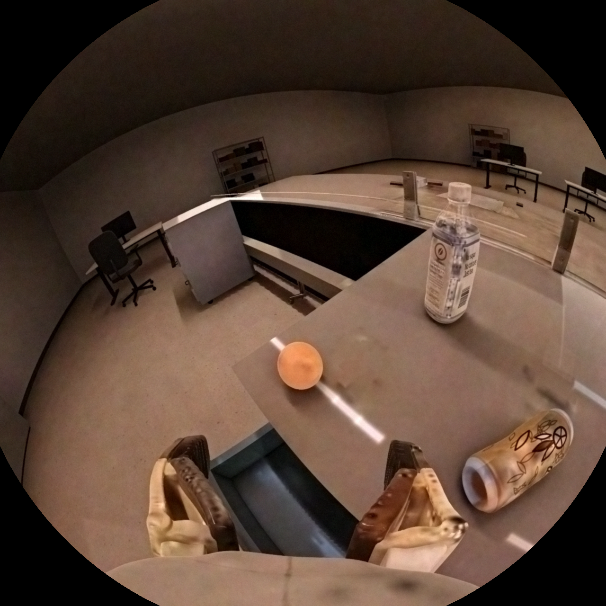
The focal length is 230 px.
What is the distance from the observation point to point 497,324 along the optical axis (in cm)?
27.0

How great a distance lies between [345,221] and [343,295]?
31.88 inches

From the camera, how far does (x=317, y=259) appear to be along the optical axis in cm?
150.8

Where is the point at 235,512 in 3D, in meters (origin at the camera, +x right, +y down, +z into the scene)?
(-0.110, 0.341, 0.256)

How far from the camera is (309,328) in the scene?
0.36m

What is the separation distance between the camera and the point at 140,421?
47.19 inches

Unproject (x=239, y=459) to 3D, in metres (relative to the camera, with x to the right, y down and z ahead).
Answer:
(-0.119, 0.296, 0.355)

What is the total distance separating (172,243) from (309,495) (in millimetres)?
1949

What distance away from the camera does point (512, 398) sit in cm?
18.1

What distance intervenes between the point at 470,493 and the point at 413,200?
0.87m

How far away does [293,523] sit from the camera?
277mm

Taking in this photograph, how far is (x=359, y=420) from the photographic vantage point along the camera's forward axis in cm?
22.9

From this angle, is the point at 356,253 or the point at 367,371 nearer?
the point at 367,371

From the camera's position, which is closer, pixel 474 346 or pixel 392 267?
pixel 474 346

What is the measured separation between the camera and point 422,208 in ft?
3.37

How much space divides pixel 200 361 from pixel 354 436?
161.6cm

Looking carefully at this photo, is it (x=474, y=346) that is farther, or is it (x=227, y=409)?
(x=227, y=409)
